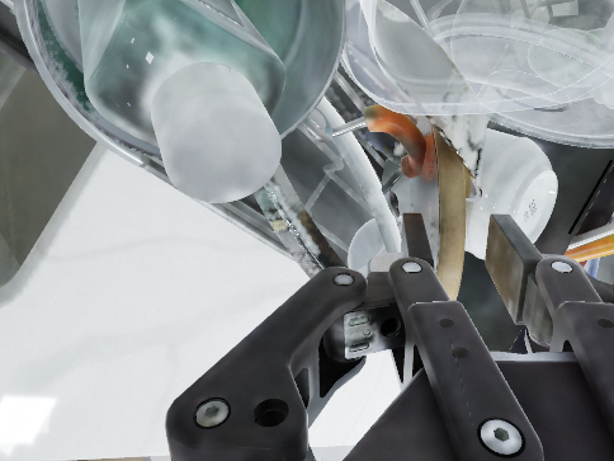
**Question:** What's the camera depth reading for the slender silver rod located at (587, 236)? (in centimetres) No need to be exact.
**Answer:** ~31 centimeters.

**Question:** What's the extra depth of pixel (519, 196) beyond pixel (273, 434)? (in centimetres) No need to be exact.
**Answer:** ~17 centimeters.

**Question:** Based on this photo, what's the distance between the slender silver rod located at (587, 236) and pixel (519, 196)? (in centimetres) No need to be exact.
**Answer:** ~11 centimeters.

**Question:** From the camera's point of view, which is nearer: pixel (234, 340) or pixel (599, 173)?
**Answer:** Pixel (599, 173).

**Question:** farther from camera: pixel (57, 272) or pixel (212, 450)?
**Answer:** Pixel (57, 272).

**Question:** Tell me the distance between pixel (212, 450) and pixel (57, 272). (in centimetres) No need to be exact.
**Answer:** ~22 centimeters.

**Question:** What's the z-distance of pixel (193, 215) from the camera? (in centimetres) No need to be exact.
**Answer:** ~30 centimeters.

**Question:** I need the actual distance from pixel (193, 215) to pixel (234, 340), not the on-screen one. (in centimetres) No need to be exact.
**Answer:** ~11 centimeters.

